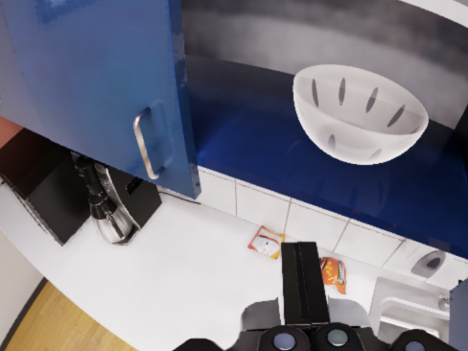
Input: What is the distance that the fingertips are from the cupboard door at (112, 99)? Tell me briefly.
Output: Something like 34.8 cm.
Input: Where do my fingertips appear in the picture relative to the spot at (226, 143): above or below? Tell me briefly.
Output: In the picture, the fingertips are below the spot at (226, 143).
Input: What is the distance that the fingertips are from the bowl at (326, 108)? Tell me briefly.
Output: Something like 39.1 cm.
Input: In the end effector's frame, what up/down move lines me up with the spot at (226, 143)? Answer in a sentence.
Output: The TCP, moving up or down in gripper coordinates to center on the spot at (226, 143), needs to go 4.2 cm down.
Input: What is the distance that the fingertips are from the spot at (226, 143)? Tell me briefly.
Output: Something like 31.3 cm.
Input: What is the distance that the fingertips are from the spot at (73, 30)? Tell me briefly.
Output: Something like 38.9 cm.
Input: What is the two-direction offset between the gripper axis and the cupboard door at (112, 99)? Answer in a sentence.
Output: You'd move 22.8 cm to the left and 4.2 cm up.
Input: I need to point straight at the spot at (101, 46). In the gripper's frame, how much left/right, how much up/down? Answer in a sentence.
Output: The alignment correction needed for the spot at (101, 46) in gripper coordinates is 21.9 cm to the left and 11.4 cm up.
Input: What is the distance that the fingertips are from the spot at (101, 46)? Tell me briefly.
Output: Something like 33.7 cm.
